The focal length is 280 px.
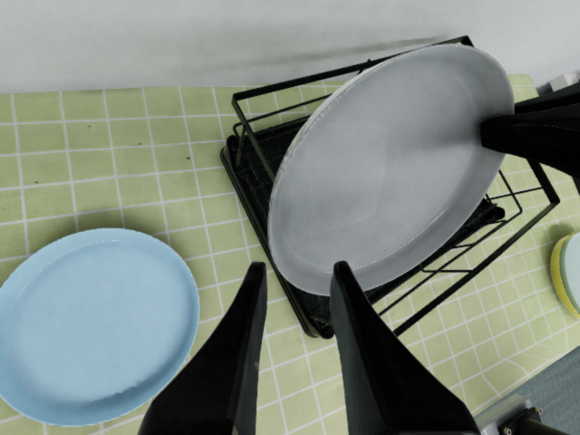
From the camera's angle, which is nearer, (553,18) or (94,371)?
(94,371)

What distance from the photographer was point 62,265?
299 millimetres

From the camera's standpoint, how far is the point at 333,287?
0.122 m

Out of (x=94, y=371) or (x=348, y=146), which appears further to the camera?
(x=94, y=371)

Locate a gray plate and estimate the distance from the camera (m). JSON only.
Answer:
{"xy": [409, 189], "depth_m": 0.218}

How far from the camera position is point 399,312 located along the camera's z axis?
17.19 inches

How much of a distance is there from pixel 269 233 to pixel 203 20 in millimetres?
285

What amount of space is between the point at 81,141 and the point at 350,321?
0.398 metres

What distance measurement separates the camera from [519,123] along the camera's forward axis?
0.173 m

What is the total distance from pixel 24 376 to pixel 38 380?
0.041 ft

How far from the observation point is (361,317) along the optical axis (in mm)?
97

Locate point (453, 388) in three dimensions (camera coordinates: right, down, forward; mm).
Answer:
(252, 263, 437)

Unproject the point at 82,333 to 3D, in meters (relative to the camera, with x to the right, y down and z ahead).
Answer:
(-0.213, 0.118, 0.290)

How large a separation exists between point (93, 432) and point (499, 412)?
0.563 metres

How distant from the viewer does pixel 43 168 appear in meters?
0.332

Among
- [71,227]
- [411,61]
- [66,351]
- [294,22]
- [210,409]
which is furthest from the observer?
[294,22]

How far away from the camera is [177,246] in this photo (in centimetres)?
35.8

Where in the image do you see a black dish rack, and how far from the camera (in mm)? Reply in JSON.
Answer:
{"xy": [544, 177], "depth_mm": 424}

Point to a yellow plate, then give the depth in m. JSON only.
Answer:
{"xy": [555, 255], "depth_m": 0.556}

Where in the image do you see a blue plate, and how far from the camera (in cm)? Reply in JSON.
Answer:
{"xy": [93, 316], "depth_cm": 29.6}

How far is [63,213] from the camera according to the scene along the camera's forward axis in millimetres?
328
